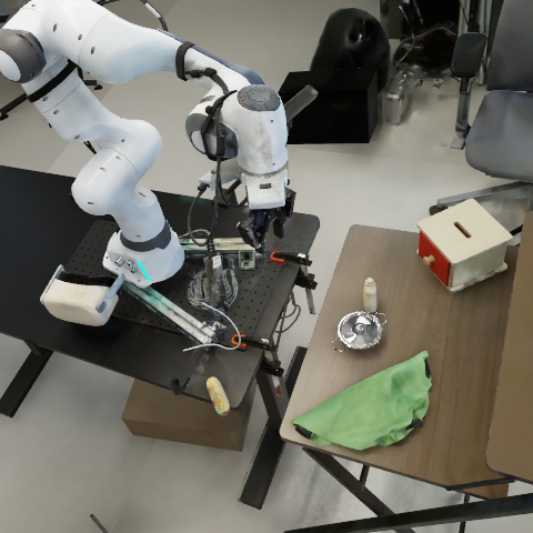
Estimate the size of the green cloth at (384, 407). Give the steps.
True size ≈ 28.1 cm
Edge pixels: (314, 443), (431, 385)
Size in the image = √((431 − 314)² + (443 − 385)²) = 131 px
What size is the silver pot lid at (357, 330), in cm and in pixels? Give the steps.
True size ≈ 9.7 cm
Edge pixels: (337, 330), (381, 330)
Size in the image = 381 − 337 = 44 px
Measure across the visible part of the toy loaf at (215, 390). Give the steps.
True size ≈ 9.7 cm
Edge pixels: (210, 377), (225, 415)
Size in the image = √((225 − 210)² + (415 − 377)²) = 41 px
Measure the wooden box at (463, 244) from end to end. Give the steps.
True size ≈ 18.4 cm
Edge pixels: (424, 262), (502, 227)
Size in the image = √((502 − 424)² + (262 − 227)²) = 85 px
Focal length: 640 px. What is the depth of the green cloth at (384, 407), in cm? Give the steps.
Distance = focal length × true size / size in the image = 640 × 28.1 / 131 = 137.3 cm
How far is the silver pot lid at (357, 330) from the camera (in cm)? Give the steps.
Distance = focal length × true size / size in the image = 640 × 9.7 / 44 = 141.1 cm
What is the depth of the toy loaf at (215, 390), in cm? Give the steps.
Distance = focal length × true size / size in the image = 640 × 9.7 / 41 = 151.4 cm
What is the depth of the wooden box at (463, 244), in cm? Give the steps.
Distance = focal length × true size / size in the image = 640 × 18.4 / 85 = 138.5 cm
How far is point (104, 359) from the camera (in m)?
1.61
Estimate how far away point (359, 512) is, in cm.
192.1
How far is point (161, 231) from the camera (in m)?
1.56
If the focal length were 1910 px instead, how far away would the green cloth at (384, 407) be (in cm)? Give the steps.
Distance = focal length × true size / size in the image = 1910 × 28.1 / 131 = 409.7 cm
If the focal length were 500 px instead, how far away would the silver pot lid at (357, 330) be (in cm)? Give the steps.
Distance = focal length × true size / size in the image = 500 × 9.7 / 44 = 110.2 cm
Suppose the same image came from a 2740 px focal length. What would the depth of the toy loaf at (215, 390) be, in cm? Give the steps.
Distance = focal length × true size / size in the image = 2740 × 9.7 / 41 = 648.2 cm
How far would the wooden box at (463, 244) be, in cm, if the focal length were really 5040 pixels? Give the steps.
Distance = focal length × true size / size in the image = 5040 × 18.4 / 85 = 1091.0 cm
